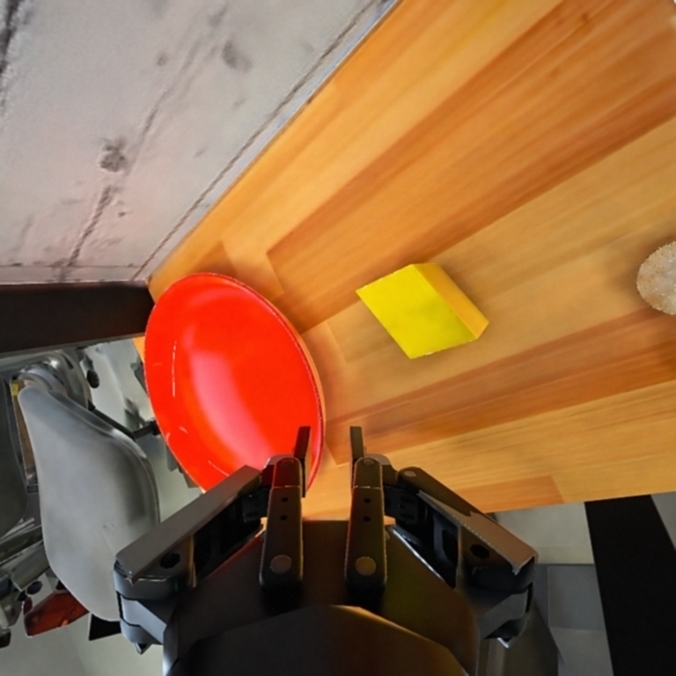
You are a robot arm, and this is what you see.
If the jaws kept going straight ahead, would they pass within 5 centimetres of the point at (228, 378)? Reply YES or NO.
Answer: NO
Am I to the right of the point at (231, 255), meaning I should slide left? Reply YES or NO.
Answer: YES
For a straight-on approach to the point at (330, 267), what lateral and vertical repositioning does the gripper need first, in centimetres?
Answer: 0.0 centimetres left, 10.1 centimetres up
remaining TCP advance to the point at (231, 255), in centimetres?
Answer: 6.4 centimetres
What's the approach distance from the fingertips to the point at (330, 267), in centimetres?
Answer: 2.3 centimetres
Moving forward 10 centimetres along where it's aimed, does the hand stay short of the point at (228, 378)? Reply YES or NO.
Answer: NO
